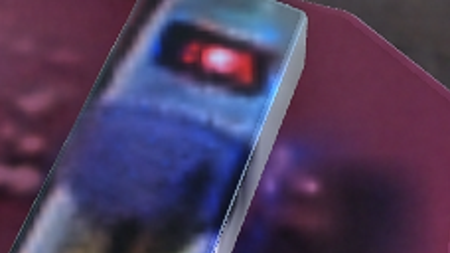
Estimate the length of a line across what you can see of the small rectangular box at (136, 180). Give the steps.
Physical size ~ 5.3 cm
Edge pixels: (61, 151), (242, 221)
Size in pixels = sqrt((242 - 61)**2 + (221 - 151)**2) = 194 px
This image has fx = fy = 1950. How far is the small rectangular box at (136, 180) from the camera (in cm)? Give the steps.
Distance from the camera = focal length * physical size / size in pixels = 1950 * 5.3 / 194 = 53.3 cm
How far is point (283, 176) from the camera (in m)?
0.561
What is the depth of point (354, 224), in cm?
55.3
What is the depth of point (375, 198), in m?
0.558
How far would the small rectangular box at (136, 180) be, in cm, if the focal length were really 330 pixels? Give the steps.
Distance from the camera = focal length * physical size / size in pixels = 330 * 5.3 / 194 = 9.0 cm
